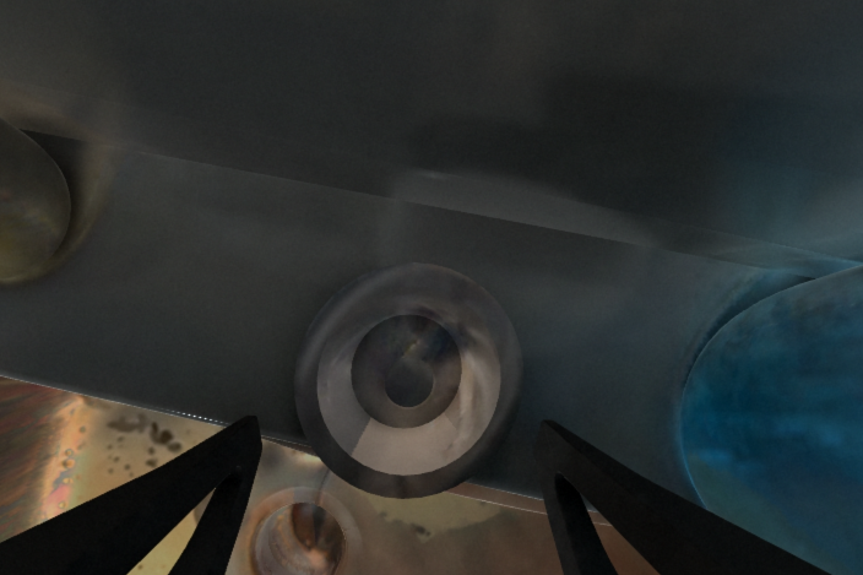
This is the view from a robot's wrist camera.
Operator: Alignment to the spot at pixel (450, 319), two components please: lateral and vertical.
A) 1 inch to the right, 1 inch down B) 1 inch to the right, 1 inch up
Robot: B
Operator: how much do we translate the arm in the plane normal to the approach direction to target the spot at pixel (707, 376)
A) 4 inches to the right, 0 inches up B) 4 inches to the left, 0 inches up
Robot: A
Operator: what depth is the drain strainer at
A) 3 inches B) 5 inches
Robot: B
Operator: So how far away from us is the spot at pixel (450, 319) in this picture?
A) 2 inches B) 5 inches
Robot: B
